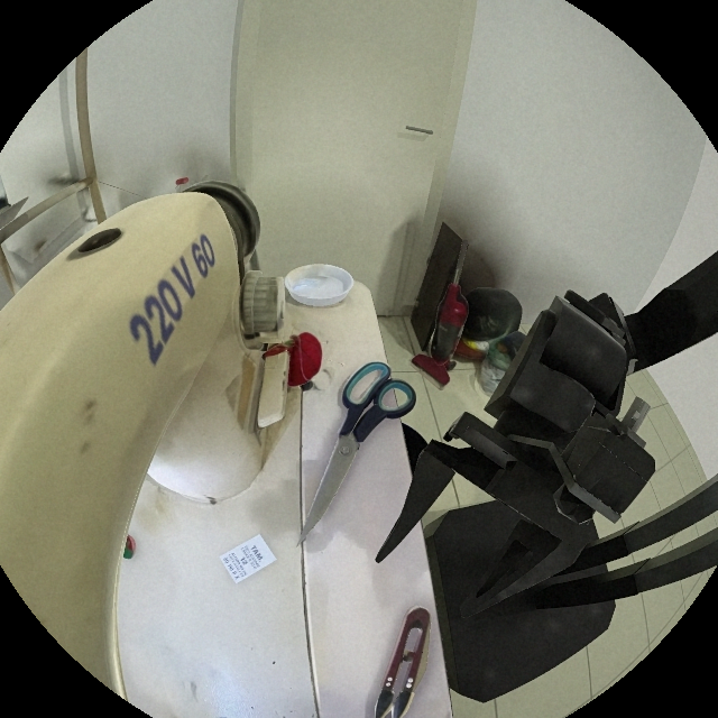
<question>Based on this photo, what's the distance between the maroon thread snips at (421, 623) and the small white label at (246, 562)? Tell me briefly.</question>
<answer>approx 146 millimetres</answer>
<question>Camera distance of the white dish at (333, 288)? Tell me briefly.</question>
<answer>Depth: 454 millimetres.</answer>
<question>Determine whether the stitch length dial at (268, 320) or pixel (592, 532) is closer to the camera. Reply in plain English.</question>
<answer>The stitch length dial at (268, 320), by the look of it.</answer>
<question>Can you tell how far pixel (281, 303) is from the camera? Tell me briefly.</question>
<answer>Roughly 206 millimetres.</answer>
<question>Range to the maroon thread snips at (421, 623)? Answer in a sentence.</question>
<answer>It's roughly 148 millimetres from the lens.</answer>
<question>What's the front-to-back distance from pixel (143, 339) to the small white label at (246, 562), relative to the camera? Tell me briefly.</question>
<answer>About 93 millimetres further away.</answer>
